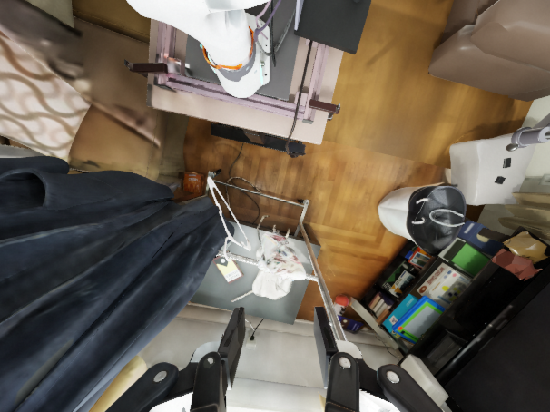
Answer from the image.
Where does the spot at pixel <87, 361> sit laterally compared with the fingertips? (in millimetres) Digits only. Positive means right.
-301
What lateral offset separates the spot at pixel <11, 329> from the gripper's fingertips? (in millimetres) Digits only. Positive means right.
-362
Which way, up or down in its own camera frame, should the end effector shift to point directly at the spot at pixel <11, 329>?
down
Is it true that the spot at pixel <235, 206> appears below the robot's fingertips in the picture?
no
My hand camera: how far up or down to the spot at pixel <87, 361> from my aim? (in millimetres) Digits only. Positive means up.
-178
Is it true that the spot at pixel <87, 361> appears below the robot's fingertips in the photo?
yes
